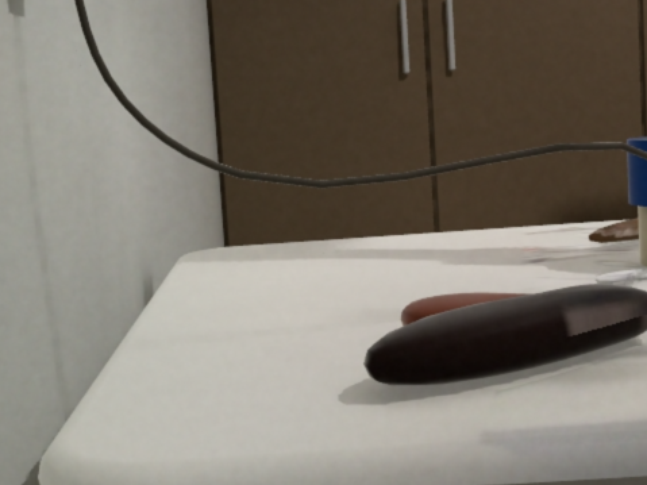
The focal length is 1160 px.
Estimate how far from the lens the point at (107,73) is.
=> 0.65 m.
What's the camera depth reading for the point at (192,3)?
=> 2.09 m.
I want to know how far the point at (423,150) is from the camera.
=> 2.56 m.
